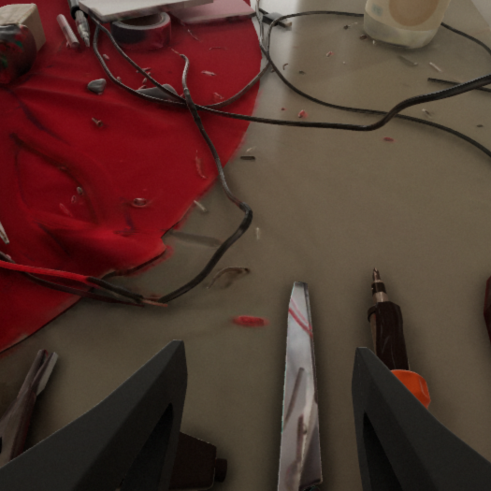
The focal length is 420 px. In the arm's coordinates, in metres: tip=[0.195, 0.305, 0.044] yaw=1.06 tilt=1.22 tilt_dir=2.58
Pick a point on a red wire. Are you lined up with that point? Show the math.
Red wire: at (120, 292)
Spot straight below the gripper: (240, 463)
Offset right in the image ≈ -0.069 m
Offset up in the image ≈ 0.072 m
Image right, in the arm's axes = (cos(yaw), sin(yaw)) = (cos(1.06), sin(1.06)) = (0.489, 0.872)
Image up, in the arm's axes = (-sin(yaw), cos(yaw)) = (-0.872, 0.489)
Move = offset right × image right + offset up × image up = -0.069 × (0.489, 0.872) + 0.072 × (-0.872, 0.489) = (-0.097, -0.025) m
Target = tip + move = (0.195, 0.305) + (-0.097, -0.025) = (0.098, 0.280) m
Distance to move = √((-0.097)² + (-0.025)²) = 0.100 m
Lined up (within 0.02 m)? 0.100 ≥ 0.02, so no
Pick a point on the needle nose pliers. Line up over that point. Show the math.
Needle nose pliers: at (11, 433)
Spot straight below the gripper: (240, 463)
Offset right in the image ≈ -0.095 m
Offset up in the image ≈ 0.001 m
Image right, in the arm's axes = (cos(yaw), sin(yaw)) = (cos(1.06), sin(1.06)) = (0.489, 0.872)
Image up, in the arm's axes = (-sin(yaw), cos(yaw)) = (-0.872, 0.489)
Move = offset right × image right + offset up × image up = -0.095 × (0.489, 0.872) + 0.001 × (-0.872, 0.489) = (-0.047, -0.082) m
Target = tip + move = (0.195, 0.305) + (-0.047, -0.082) = (0.148, 0.223) m
Distance to move = √((-0.047)² + (-0.082)²) = 0.095 m
Lined up before the move (within 0.02 m)? 0.095 ≥ 0.02, so no
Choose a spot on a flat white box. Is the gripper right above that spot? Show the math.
Flat white box: at (170, 0)
Spot straight below the gripper: (240, 463)
Offset right in the image ≈ -0.107 m
Offset up in the image ≈ 0.417 m
Image right, in the arm's axes = (cos(yaw), sin(yaw)) = (cos(1.06), sin(1.06)) = (0.489, 0.872)
Image up, in the arm's axes = (-sin(yaw), cos(yaw)) = (-0.872, 0.489)
Move = offset right × image right + offset up × image up = -0.107 × (0.489, 0.872) + 0.417 × (-0.872, 0.489) = (-0.416, 0.111) m
Target = tip + move = (0.195, 0.305) + (-0.416, 0.111) = (-0.221, 0.416) m
Distance to move = √((-0.416)² + 0.111²) = 0.431 m
Lined up (within 0.02 m)? 0.431 ≥ 0.02, so no
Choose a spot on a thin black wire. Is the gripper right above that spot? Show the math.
Thin black wire: at (350, 108)
Spot straight below the gripper: (240, 463)
Offset right in the image ≈ 0.077 m
Offset up in the image ≈ 0.290 m
Image right, in the arm's axes = (cos(yaw), sin(yaw)) = (cos(1.06), sin(1.06)) = (0.489, 0.872)
Image up, in the arm's axes = (-sin(yaw), cos(yaw)) = (-0.872, 0.489)
Move = offset right × image right + offset up × image up = 0.077 × (0.489, 0.872) + 0.290 × (-0.872, 0.489) = (-0.215, 0.209) m
Target = tip + move = (0.195, 0.305) + (-0.215, 0.209) = (-0.020, 0.514) m
Distance to move = √((-0.215)² + 0.209²) = 0.300 m
Lined up (within 0.02 m)? 0.300 ≥ 0.02, so no
